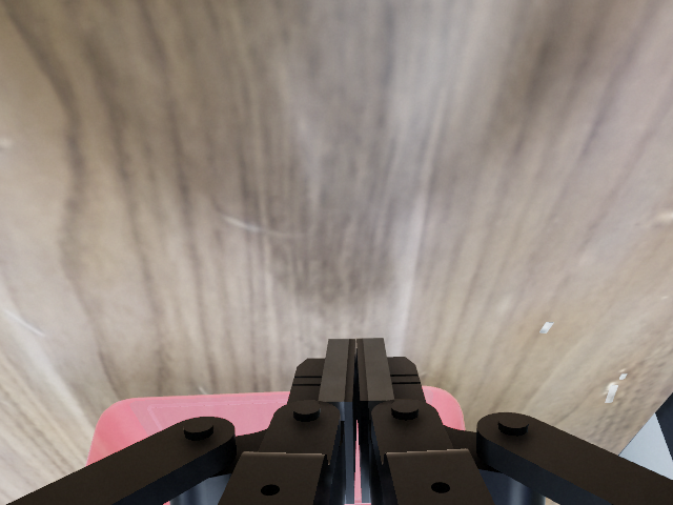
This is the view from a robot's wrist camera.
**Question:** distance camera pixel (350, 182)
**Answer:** 137 millimetres

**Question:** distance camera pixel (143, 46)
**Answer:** 111 millimetres

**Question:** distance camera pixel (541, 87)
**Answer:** 118 millimetres

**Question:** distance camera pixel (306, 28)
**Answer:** 109 millimetres

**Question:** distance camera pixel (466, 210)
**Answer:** 144 millimetres

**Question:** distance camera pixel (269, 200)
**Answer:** 141 millimetres

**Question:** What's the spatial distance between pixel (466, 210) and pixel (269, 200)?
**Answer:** 45 millimetres

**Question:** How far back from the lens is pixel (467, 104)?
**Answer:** 121 millimetres

